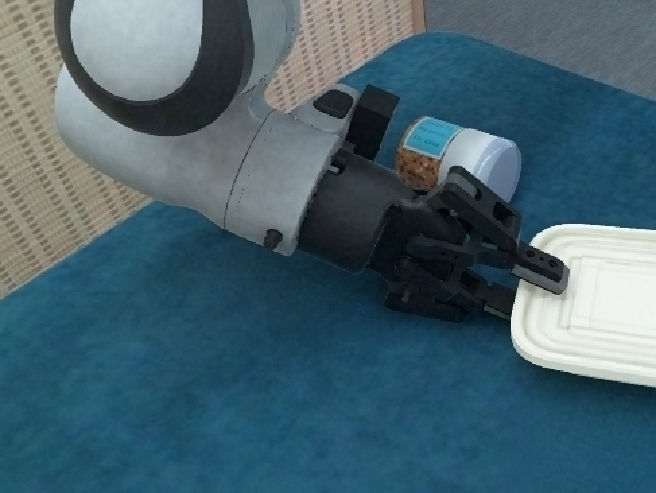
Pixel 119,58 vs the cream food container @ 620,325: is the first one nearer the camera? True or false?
true

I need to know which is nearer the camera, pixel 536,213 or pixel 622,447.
pixel 622,447

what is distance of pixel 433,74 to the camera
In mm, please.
775

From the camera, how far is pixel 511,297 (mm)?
522

